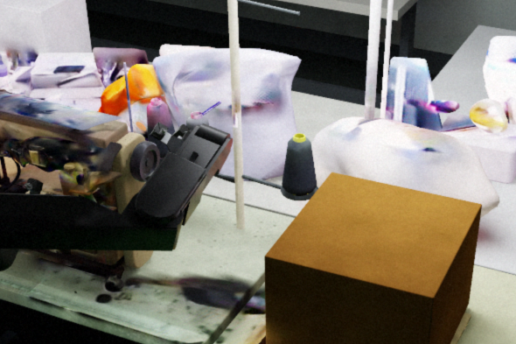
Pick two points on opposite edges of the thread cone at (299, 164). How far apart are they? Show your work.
Actual span: about 14.7 cm
Edge pixels: (299, 133), (299, 195)
Span in pixels = 195 - 133 = 62 px
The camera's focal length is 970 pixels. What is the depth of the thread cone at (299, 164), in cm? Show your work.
Depth = focal length * actual span / span in pixels = 970 * 14.7 / 62 = 230.0 cm
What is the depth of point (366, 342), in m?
1.931
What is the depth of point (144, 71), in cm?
264.5
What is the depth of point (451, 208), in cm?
206.7
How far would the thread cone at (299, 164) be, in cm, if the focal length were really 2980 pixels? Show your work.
Depth = focal length * actual span / span in pixels = 2980 * 14.7 / 62 = 706.5 cm
